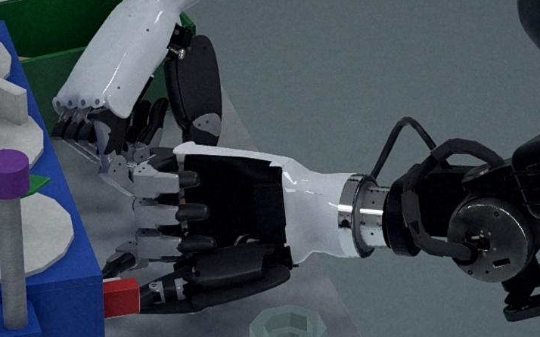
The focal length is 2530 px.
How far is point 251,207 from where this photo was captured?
64.94 inches

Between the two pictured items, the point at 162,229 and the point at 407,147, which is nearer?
the point at 162,229

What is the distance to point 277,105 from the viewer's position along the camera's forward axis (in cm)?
339.1

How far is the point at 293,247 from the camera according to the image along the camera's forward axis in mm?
1654

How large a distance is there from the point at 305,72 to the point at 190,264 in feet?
5.991

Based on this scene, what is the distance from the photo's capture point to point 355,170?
325.2 cm

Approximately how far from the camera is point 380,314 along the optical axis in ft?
9.777

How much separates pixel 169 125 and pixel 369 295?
3.726ft

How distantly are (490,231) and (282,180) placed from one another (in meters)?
0.146

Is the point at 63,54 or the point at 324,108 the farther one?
the point at 324,108

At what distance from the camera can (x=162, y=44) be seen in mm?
1761

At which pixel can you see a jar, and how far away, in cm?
(274, 332), 162.5 cm

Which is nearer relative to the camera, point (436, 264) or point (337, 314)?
point (337, 314)

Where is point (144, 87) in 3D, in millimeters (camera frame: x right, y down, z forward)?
(-87, -56, 1753)

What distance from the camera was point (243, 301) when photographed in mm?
1713

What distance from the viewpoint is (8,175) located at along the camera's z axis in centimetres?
141.4

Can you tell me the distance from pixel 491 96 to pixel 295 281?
171.2cm

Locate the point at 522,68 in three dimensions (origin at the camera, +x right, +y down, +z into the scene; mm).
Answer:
(347, -138, 3477)
